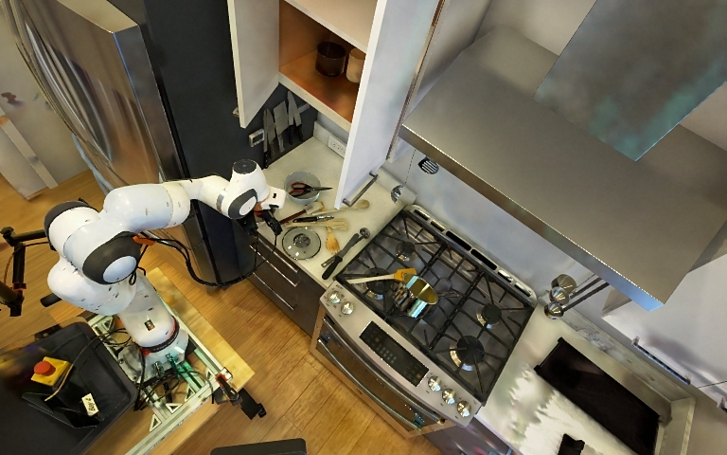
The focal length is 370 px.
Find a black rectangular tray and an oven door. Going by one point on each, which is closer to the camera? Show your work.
Black rectangular tray: pixel (564, 373), depth ≈ 159.2 cm
Oven door: pixel (371, 393), depth ≈ 183.0 cm
Comparison: 159.2 < 183.0
Closer to the camera: black rectangular tray
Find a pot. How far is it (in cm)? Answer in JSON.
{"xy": [419, 292], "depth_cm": 162.4}
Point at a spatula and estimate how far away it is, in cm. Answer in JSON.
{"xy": [398, 273], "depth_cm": 165.6}
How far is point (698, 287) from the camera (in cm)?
94.4
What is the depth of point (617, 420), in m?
1.523
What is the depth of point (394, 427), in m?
2.173
